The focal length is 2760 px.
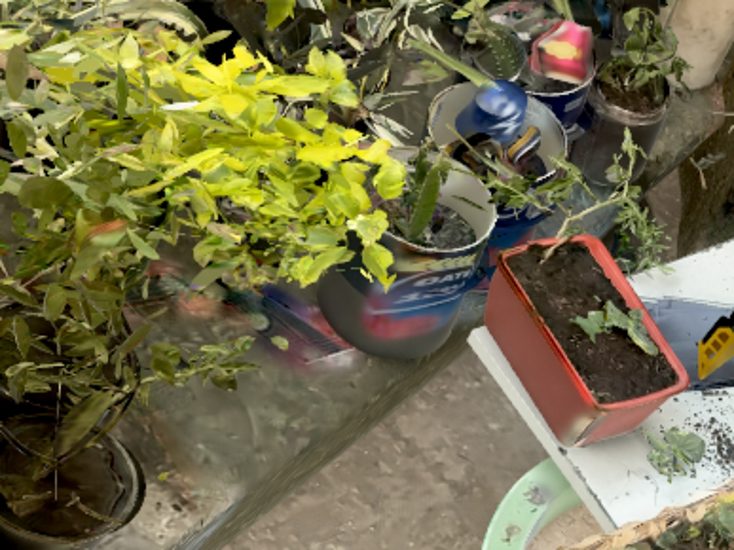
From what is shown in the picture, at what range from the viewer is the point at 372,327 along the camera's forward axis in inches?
118.91

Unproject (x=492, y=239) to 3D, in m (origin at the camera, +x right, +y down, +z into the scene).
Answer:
(0.141, -0.040, 3.111)

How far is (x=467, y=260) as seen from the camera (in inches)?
116.90

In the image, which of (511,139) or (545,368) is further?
(511,139)

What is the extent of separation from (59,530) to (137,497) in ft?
0.293

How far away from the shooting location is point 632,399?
8.851 ft

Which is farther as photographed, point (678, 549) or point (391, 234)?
point (391, 234)

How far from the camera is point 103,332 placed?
2806 millimetres

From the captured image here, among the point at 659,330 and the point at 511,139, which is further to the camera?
the point at 511,139

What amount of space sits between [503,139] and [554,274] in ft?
1.199

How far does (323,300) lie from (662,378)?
1.585 feet

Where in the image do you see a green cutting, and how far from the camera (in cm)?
(638, 336), 275.0 cm

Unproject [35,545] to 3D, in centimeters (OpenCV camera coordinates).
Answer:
(-31.2, 25.4, 259.6)

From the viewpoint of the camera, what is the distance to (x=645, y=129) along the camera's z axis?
3.258m

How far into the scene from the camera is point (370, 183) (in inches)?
120.13

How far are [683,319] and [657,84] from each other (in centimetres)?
47.1

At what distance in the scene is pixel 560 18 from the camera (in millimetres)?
3271

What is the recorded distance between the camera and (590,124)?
3237mm
